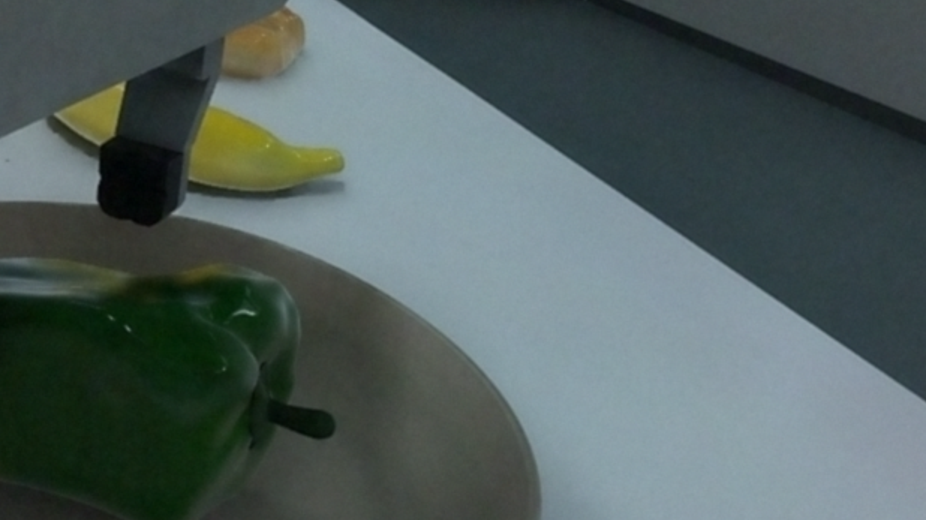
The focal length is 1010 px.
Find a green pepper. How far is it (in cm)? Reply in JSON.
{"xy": [101, 351], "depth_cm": 18.3}
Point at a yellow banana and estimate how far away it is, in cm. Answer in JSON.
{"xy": [262, 159], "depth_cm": 42.8}
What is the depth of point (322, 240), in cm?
40.8
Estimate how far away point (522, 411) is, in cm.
31.4
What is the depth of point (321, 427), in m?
0.208
